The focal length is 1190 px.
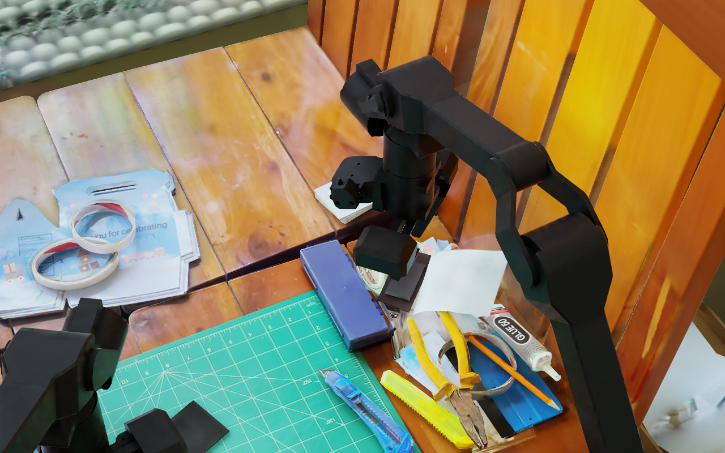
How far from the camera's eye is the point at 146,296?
1.41 m

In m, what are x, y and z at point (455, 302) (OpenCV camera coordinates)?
(0.106, 0.086, 1.357)

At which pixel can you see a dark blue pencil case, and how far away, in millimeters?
(348, 289), 1404 millimeters

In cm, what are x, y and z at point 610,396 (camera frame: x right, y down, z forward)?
(22.4, 15.4, 107.4)

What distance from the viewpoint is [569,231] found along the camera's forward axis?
3.416ft

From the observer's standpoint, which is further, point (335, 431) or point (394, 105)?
point (335, 431)

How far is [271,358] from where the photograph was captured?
1360 millimetres

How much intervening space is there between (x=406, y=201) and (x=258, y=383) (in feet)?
0.88

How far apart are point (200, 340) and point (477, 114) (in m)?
0.46

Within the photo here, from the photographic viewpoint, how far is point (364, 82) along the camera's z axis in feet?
4.21

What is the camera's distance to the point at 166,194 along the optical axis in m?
1.52

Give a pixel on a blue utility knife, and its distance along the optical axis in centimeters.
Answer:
[333,379], 132.8 centimeters

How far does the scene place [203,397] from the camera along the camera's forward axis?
1.32 meters

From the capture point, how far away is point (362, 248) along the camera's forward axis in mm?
1268

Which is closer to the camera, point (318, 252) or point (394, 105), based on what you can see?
point (394, 105)

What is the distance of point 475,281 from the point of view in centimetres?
136.5

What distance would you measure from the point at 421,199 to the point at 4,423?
22.27 inches

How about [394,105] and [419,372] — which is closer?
[394,105]

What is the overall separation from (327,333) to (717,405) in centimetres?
49.1

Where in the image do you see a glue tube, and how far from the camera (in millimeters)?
(511,334), 1356 millimeters

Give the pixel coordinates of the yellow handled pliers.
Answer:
[469,421]
